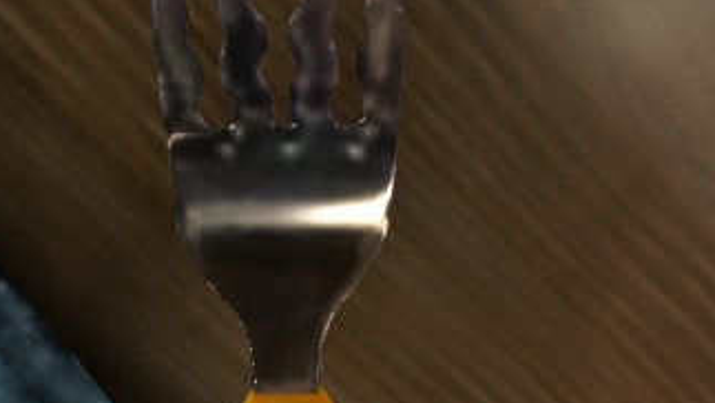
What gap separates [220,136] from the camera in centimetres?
8.5

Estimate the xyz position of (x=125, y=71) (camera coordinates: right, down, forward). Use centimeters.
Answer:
(-3.8, -2.1, 12.2)

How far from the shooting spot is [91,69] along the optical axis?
0.398 feet

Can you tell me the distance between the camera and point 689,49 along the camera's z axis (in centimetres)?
12.9

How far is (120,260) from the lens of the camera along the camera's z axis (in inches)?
5.27

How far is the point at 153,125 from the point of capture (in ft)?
0.412

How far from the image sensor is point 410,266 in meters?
0.139

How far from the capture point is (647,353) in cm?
14.9

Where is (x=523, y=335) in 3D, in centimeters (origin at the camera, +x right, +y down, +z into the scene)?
(2.9, 2.4, 14.5)

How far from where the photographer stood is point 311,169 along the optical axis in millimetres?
88

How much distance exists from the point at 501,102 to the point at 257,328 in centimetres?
6.1

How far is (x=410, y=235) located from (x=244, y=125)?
0.190ft

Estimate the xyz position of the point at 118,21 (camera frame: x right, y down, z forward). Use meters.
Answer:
(-0.038, -0.028, 0.119)

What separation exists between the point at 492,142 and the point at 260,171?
0.055 meters

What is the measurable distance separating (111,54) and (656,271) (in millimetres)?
100

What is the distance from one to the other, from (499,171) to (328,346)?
4.4 cm

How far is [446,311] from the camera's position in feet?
0.467
